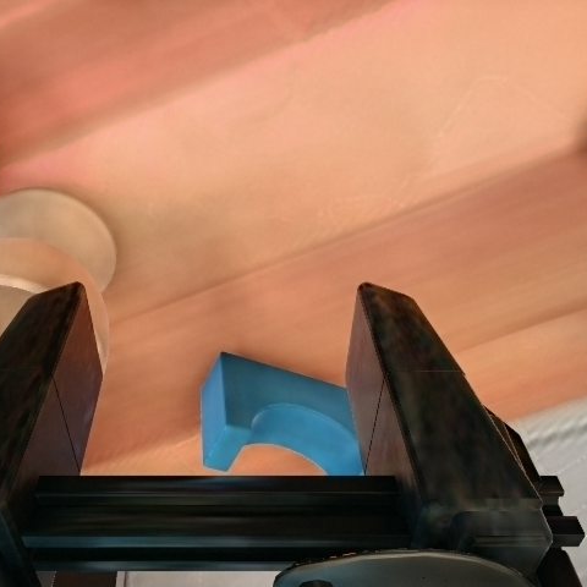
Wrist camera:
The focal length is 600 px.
Input: How far away is the spot at (263,431) from the hand's fingertips?
Output: 9.4 cm
Input: how far r the fingers from the spot at (240,438)
Output: 7.4 cm
